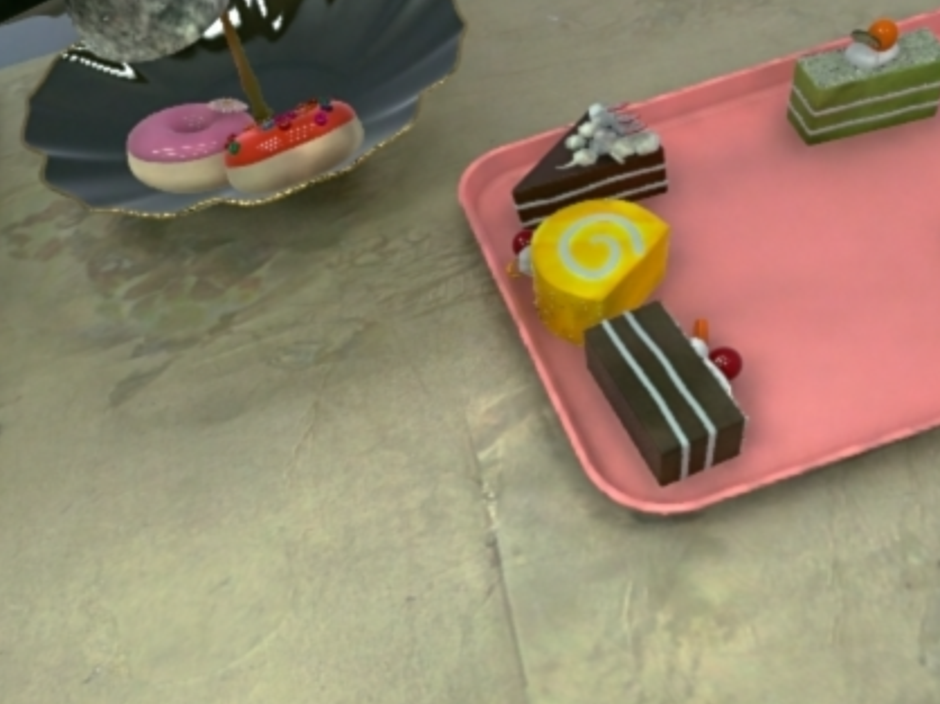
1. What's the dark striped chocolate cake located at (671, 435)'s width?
Around 2.0 inches
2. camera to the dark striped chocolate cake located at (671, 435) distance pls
Around 11.6 inches
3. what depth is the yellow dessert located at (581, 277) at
Around 13.2 inches
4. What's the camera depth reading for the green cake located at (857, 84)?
Around 15.0 inches
